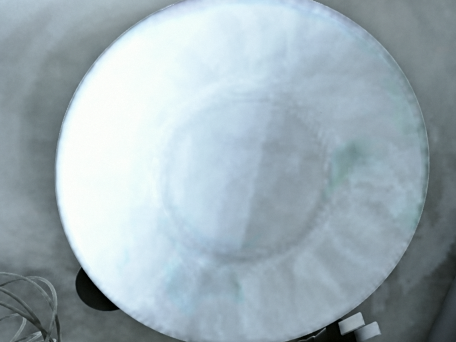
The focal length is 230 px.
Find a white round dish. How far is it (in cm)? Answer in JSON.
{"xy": [257, 212], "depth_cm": 12.1}
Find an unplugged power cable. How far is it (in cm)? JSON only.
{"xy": [338, 336], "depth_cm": 12.4}
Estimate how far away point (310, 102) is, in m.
0.105
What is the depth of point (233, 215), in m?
0.120
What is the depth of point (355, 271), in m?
0.106
